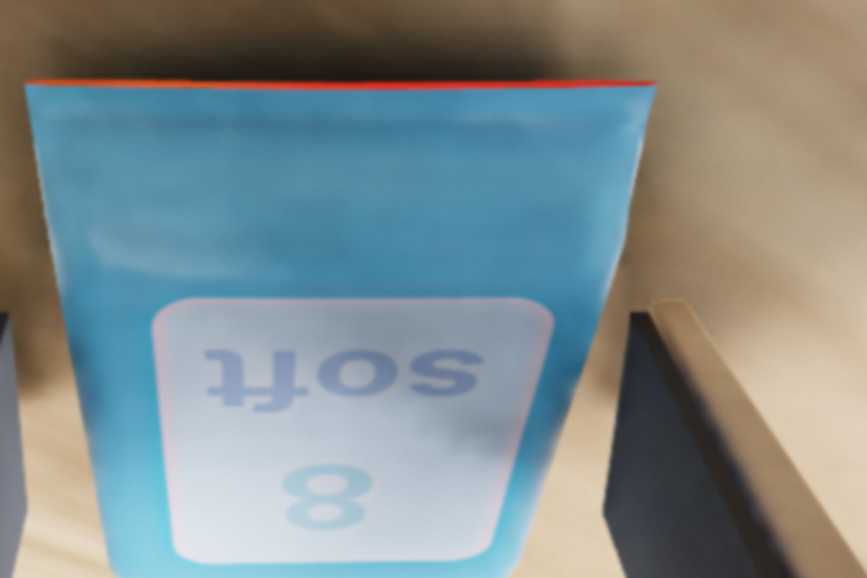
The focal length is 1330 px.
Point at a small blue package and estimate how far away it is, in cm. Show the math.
Location: (304, 252)
Opposite edges: (67, 334), (594, 336)
Size in pixels = sqrt((594 - 67)**2 + (336 - 334)**2) = 527 px
Physical size ~ 5.1 cm
Distance = focal length * physical size / size in pixels = 1330 * 5.1 / 527 = 12.9 cm
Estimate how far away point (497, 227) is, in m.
0.118
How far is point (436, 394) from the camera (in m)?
0.134
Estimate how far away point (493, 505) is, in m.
0.152
